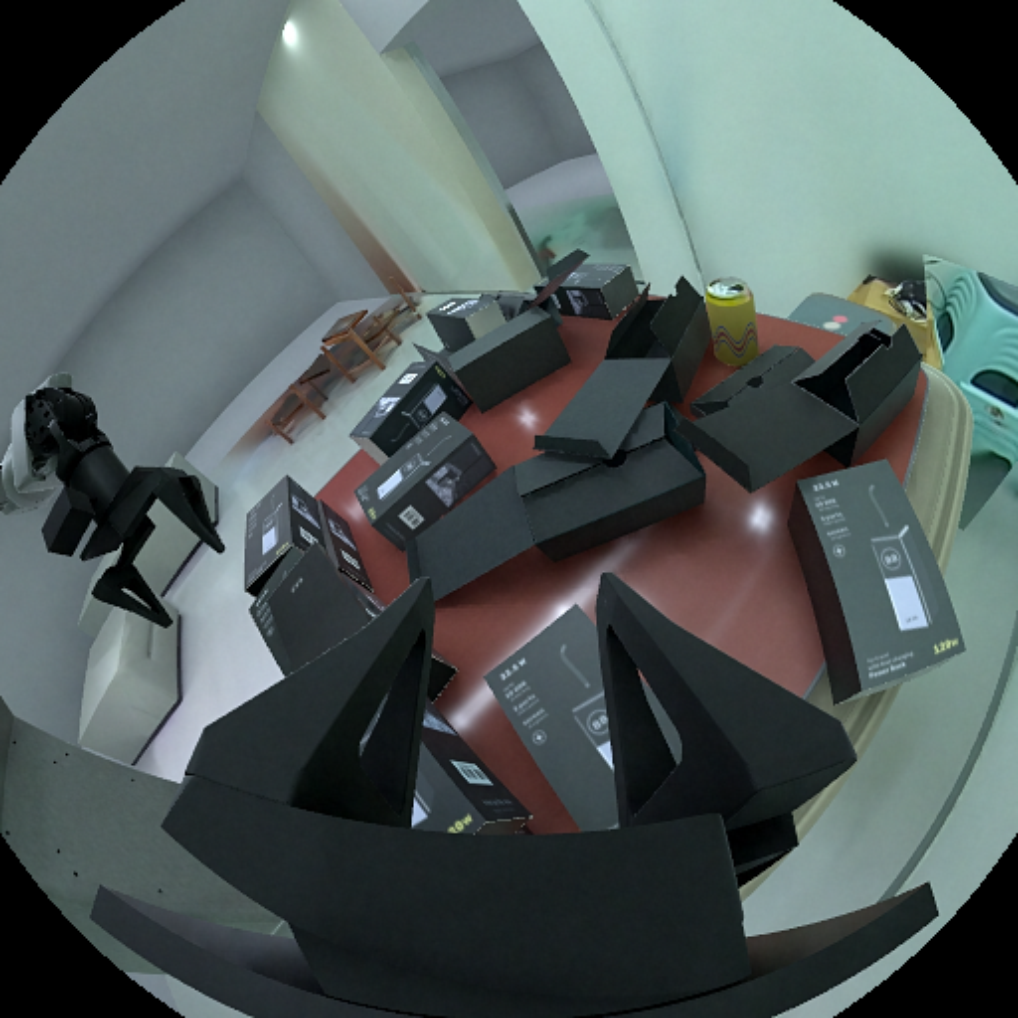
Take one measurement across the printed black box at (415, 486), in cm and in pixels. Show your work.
True span ≈ 17.7 cm
Endpoints: (371, 526), (473, 435)
Apparent span = √((473 − 371)² + (526 − 435)²) = 137 px
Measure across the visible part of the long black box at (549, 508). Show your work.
True span ≈ 10.9 cm
Endpoints: (529, 459), (569, 556)
Apparent span = √((569 − 529)² + (556 − 459)²) = 105 px
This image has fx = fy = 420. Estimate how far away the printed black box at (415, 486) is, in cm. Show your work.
Distance from the camera = focal length × true span ÷ apparent span = 420 × 17.7 ÷ 137 = 54.3 cm
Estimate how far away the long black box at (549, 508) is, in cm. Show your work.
Distance from the camera = focal length × true span ÷ apparent span = 420 × 10.9 ÷ 105 = 43.6 cm
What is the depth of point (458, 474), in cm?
55.0
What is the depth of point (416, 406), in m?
0.640
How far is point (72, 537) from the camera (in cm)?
17.3
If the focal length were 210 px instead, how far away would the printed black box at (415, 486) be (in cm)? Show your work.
Distance from the camera = focal length × true span ÷ apparent span = 210 × 17.7 ÷ 137 = 27.1 cm
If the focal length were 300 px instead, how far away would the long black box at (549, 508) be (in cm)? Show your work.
Distance from the camera = focal length × true span ÷ apparent span = 300 × 10.9 ÷ 105 = 31.1 cm
